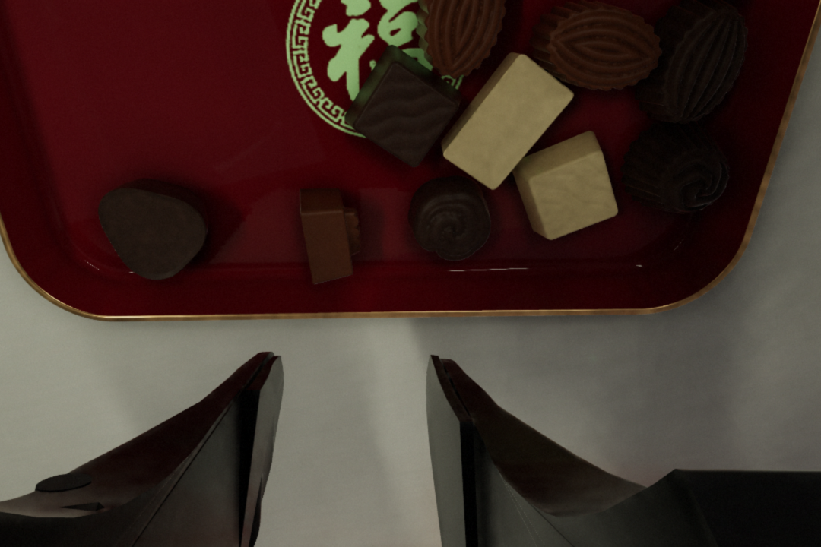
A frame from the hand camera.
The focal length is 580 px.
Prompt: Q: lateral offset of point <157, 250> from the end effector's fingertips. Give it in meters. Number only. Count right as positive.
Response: -0.067

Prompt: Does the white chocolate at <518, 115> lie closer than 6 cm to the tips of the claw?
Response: no

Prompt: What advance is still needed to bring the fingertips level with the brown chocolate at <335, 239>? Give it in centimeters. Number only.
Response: 5.0

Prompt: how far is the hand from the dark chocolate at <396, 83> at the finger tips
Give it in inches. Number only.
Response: 3.1

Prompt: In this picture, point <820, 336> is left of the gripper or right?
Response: right

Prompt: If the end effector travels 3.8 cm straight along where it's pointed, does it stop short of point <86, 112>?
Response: yes

